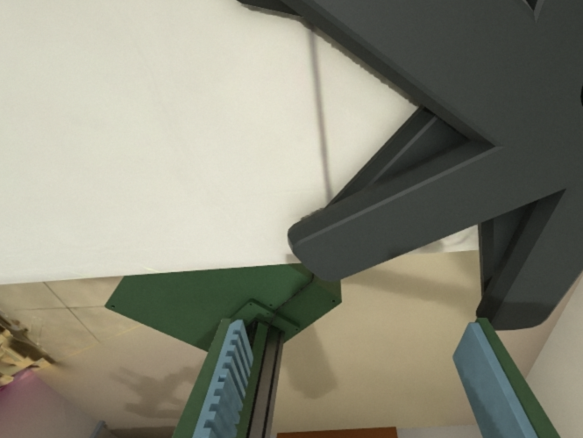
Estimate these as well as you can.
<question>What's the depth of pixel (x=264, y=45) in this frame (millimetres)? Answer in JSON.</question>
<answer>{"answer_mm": 101}</answer>
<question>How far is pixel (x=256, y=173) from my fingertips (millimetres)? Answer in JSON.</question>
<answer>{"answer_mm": 85}</answer>
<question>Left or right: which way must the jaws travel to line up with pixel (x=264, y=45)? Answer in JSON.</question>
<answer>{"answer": "left"}</answer>
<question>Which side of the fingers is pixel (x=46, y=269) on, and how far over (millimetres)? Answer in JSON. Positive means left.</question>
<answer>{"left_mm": 175}</answer>
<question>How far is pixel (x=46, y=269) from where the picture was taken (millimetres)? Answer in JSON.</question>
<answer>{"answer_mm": 167}</answer>
